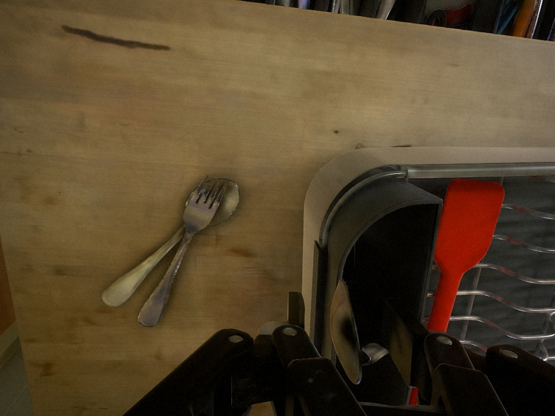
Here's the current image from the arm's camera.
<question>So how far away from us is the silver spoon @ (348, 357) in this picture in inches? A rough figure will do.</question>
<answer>5</answer>
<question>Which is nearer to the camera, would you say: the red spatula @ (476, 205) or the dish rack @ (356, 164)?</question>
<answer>dish rack</answer>
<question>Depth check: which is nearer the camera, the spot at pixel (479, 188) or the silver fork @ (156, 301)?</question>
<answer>spot at pixel (479, 188)</answer>
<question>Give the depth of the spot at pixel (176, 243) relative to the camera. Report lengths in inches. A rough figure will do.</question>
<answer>13</answer>
